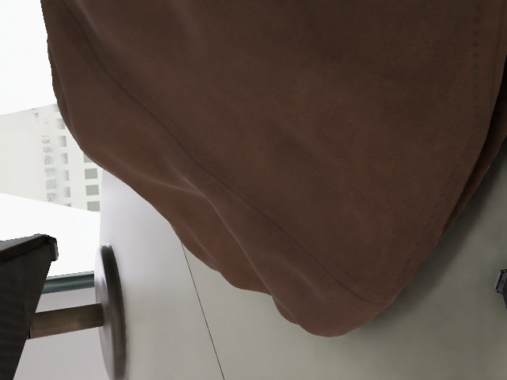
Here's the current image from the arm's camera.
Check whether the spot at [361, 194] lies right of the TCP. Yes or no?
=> Yes.
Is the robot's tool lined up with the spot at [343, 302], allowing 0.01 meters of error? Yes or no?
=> No.
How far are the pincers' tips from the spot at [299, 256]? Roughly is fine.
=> Approx. 2 centimeters.
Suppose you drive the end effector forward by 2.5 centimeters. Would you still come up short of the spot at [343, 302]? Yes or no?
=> No.
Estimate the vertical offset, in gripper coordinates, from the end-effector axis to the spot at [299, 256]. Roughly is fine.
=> Down 1 centimeter.
